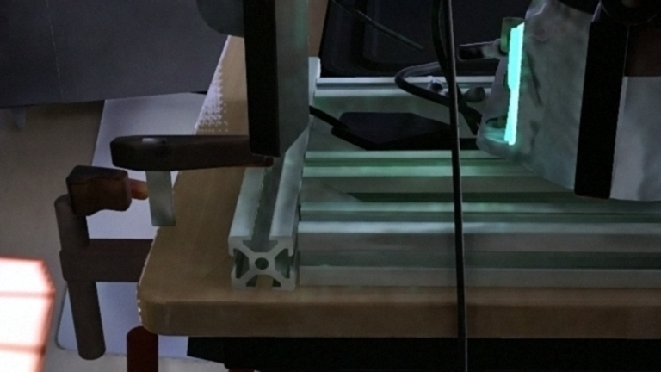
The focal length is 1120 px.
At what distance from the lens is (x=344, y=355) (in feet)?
2.340

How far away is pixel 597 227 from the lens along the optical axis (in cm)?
65.5

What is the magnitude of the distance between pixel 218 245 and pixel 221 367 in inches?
42.20

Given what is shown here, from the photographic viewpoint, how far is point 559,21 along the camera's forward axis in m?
0.646

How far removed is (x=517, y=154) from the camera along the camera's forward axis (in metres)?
0.693

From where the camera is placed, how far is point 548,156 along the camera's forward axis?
2.206ft

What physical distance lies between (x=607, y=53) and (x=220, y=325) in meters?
0.487

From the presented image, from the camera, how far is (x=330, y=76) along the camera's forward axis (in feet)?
3.020

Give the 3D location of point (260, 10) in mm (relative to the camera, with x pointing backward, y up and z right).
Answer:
(-233, 36, -15)

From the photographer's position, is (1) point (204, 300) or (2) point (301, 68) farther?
(1) point (204, 300)

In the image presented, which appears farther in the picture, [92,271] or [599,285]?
[92,271]

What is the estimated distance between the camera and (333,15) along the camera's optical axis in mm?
1046

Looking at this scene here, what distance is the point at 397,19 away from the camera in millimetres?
1058

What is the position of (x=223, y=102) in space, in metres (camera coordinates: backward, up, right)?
(-0.925, 0.068, -0.088)

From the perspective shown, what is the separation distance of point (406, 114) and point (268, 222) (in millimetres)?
171

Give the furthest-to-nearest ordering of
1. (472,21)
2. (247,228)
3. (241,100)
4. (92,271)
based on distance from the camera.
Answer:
(472,21), (241,100), (92,271), (247,228)

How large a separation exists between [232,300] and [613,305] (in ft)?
0.732

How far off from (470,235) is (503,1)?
49.3 centimetres

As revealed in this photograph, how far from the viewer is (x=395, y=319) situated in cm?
66.5

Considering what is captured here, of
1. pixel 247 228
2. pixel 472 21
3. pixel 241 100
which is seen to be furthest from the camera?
pixel 472 21

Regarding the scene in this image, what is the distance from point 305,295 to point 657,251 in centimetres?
20.8

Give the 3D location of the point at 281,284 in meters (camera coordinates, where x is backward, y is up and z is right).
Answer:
(-0.673, -0.059, -0.029)

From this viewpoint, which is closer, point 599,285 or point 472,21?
point 599,285
